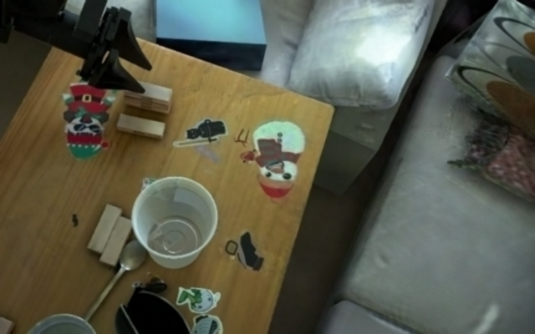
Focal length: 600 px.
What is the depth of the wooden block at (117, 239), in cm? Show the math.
Physical span ≈ 7.6 cm
Edges: (107, 264), (126, 218)
Span in the image = √((126 - 107)² + (264 - 218)²) = 50 px
Depth = focal length × physical span / span in the image = 600 × 7.6 / 50 = 91.2 cm
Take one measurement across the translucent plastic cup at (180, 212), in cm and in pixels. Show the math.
Physical span ≈ 11.7 cm
Edges: (145, 248), (205, 188)
Span in the image = √((205 - 145)² + (248 - 188)²) = 85 px
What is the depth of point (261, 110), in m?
1.055
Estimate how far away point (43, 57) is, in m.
2.063
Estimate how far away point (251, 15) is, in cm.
169.9
